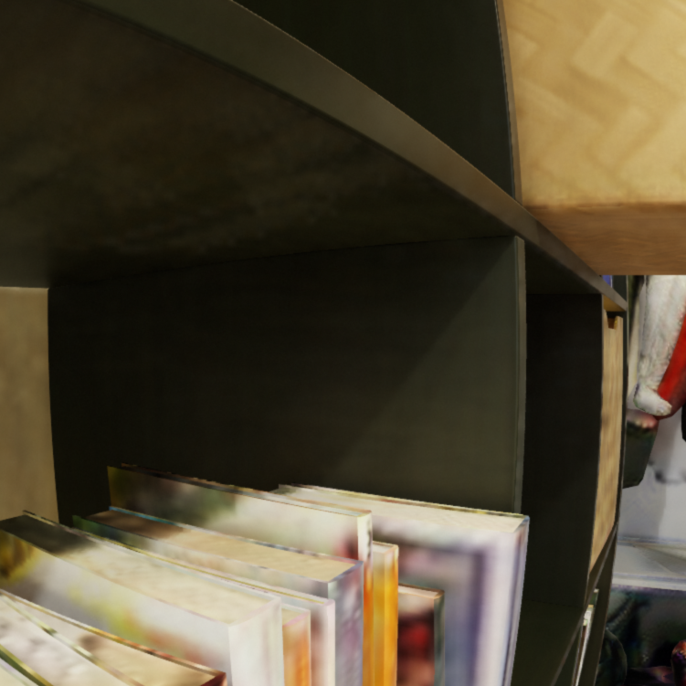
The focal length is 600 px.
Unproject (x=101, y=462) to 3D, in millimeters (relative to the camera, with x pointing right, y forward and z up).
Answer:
(-185, 427, -91)

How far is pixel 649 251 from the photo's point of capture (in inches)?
15.41

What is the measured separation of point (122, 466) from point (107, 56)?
230 mm

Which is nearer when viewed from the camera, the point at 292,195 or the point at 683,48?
the point at 292,195

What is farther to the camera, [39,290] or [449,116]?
[39,290]

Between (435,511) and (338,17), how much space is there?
27.4 cm

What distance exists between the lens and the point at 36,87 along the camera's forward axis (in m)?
0.096

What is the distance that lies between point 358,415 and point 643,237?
0.210m

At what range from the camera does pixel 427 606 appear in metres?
0.225

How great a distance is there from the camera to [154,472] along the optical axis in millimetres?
268

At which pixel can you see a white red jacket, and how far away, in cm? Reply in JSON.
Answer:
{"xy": [671, 333], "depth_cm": 120.8}

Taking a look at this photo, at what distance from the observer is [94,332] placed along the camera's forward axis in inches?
16.88

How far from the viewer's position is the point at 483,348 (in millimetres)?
276

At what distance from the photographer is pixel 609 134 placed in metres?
0.271

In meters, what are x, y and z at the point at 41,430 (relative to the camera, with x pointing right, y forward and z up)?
(-0.265, 0.476, -0.075)

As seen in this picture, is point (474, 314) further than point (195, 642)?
Yes

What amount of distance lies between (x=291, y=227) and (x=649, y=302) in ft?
4.042

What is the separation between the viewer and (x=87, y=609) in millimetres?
163
